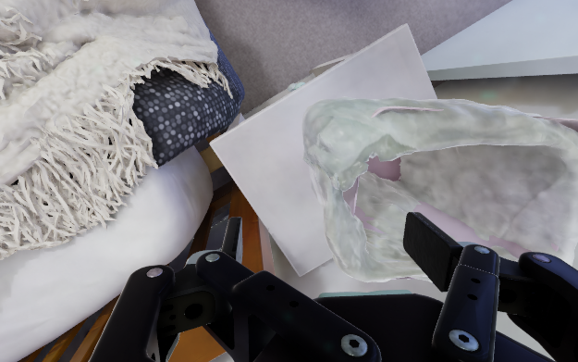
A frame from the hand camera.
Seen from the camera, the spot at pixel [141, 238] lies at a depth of 46 cm.
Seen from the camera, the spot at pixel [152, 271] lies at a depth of 10 cm.
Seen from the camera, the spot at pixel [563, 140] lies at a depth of 28 cm.
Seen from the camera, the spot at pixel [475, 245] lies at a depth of 12 cm.
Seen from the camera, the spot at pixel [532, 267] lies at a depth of 11 cm.
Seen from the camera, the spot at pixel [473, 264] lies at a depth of 11 cm.
